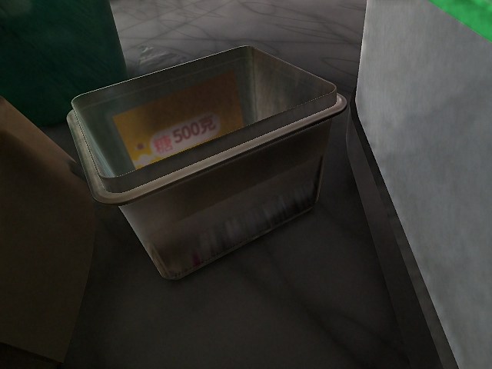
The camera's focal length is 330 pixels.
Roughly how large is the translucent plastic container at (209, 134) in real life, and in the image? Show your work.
Actual size ≈ 18.3 cm
Opposite edges: (93, 198), (332, 120)
Size in the image = √((332 − 93)² + (198 − 120)²) = 251 px
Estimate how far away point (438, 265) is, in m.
0.149
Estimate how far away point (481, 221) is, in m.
0.115
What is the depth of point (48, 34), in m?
0.467
